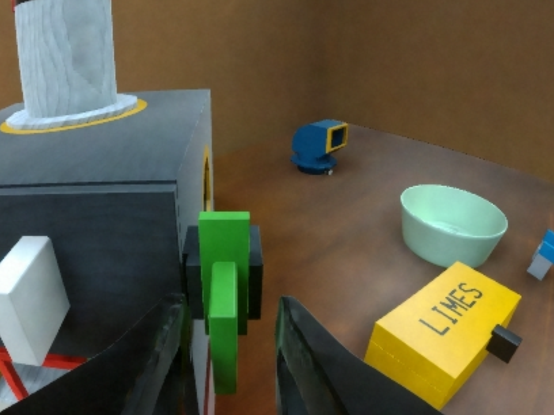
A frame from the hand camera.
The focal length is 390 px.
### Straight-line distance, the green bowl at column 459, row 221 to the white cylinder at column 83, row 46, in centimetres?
About 42.0 centimetres apart.

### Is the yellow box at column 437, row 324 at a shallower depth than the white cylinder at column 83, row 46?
Nope

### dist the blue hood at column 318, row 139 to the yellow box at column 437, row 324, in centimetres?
Approximately 35.2 centimetres.

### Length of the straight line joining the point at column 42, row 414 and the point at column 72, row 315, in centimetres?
Somewhere around 7.6 centimetres.

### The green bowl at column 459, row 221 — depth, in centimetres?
The green bowl at column 459, row 221 sits about 42.3 centimetres away.

